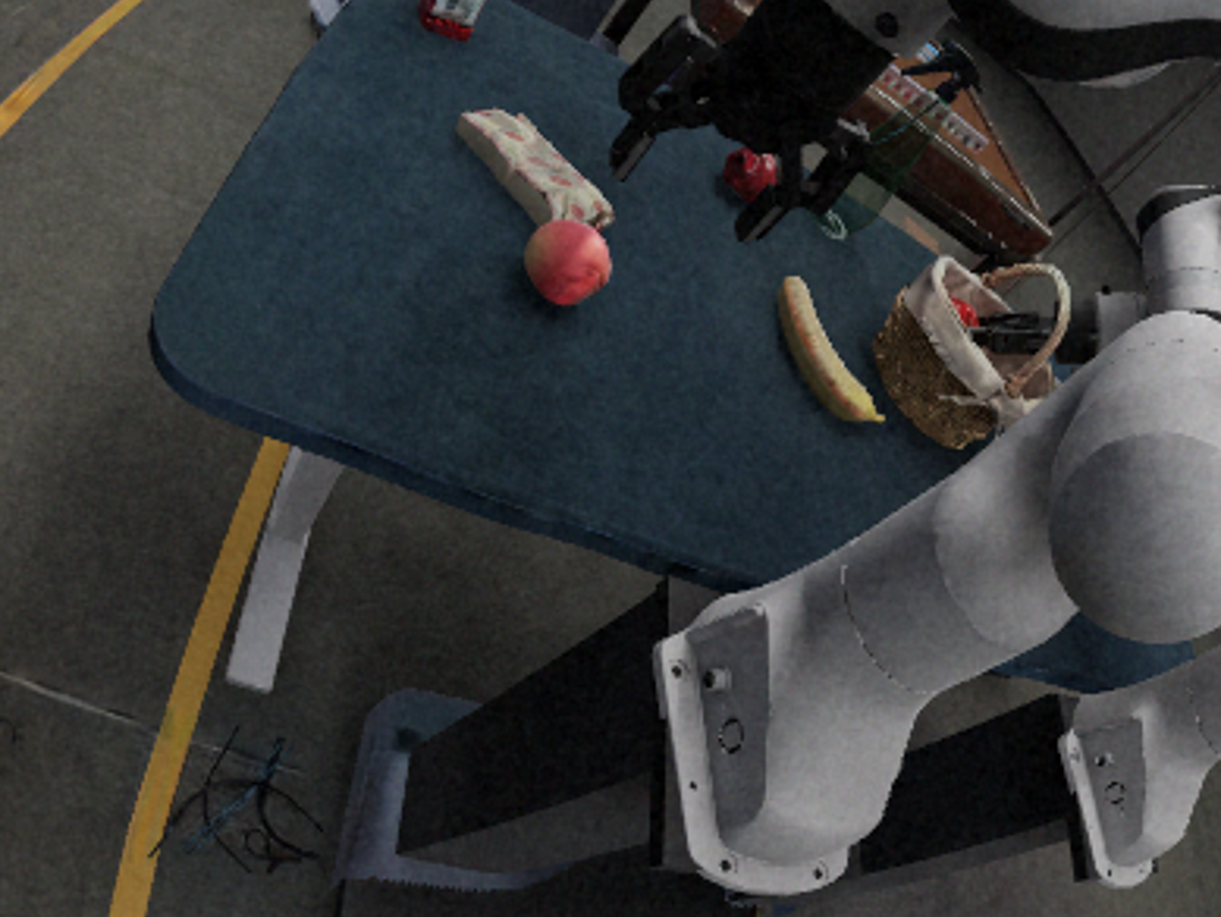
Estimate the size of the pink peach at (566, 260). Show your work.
Real size ≈ 6.6 cm
Endpoints: (530, 282), (602, 239)
Size in pixels = sqrt((602 - 530)^2 + (282 - 239)^2) = 84 px
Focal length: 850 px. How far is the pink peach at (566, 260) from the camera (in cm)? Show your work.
Distance = focal length * real size / size in pixels = 850 * 6.6 / 84 = 66.8 cm
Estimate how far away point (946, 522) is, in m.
0.417
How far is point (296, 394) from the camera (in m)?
0.520
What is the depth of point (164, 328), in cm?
49.0
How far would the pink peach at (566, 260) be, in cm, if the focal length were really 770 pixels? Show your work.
Distance = focal length * real size / size in pixels = 770 * 6.6 / 84 = 60.5 cm
